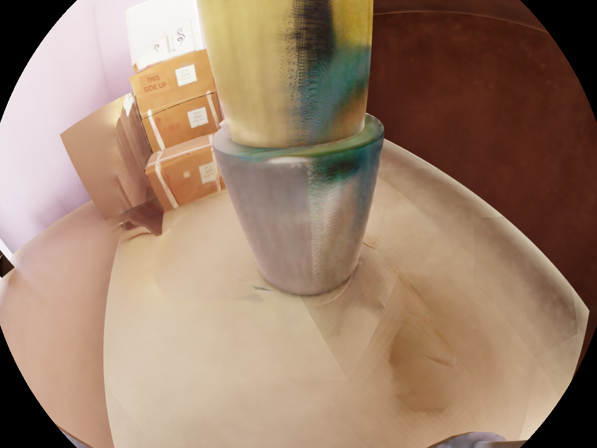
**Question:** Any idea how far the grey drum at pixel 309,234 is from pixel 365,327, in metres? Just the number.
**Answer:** 0.244

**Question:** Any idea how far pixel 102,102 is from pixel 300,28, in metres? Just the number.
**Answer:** 1.298

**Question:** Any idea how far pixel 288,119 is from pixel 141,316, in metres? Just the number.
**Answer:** 0.574

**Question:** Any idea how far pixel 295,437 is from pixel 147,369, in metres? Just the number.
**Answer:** 0.348

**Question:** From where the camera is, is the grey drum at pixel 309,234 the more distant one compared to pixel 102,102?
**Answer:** nope

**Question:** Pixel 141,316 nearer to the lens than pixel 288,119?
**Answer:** nope

